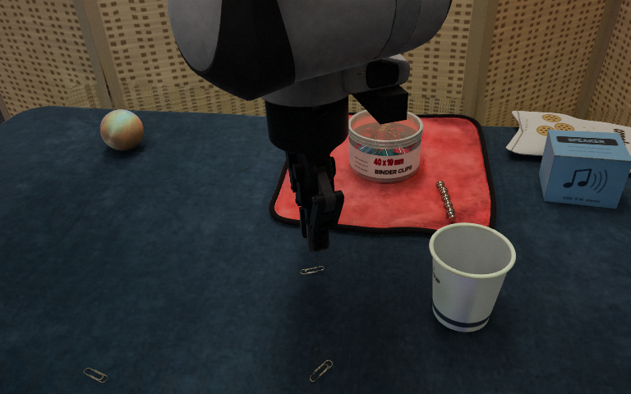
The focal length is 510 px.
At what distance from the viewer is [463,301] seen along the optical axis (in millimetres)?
468

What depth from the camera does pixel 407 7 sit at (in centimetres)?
29.7

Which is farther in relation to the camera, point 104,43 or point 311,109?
point 104,43

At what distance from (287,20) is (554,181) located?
0.510 metres

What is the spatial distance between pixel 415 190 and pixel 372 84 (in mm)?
292

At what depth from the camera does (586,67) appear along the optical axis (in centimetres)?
158.3

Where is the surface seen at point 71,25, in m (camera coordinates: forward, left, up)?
(1.282, 0.616, 0.433)

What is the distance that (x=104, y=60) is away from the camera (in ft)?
4.288

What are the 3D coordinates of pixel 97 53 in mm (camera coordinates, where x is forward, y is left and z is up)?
(1294, 557, 366)

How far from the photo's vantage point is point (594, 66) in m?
1.597

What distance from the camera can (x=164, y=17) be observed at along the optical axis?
130.2 cm

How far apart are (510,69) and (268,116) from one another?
115.5 centimetres

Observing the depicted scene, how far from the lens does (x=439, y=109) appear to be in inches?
56.34

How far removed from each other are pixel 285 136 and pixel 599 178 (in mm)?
428

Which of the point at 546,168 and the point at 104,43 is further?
the point at 104,43

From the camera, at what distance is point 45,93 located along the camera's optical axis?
147.3 cm

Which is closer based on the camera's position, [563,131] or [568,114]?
[563,131]
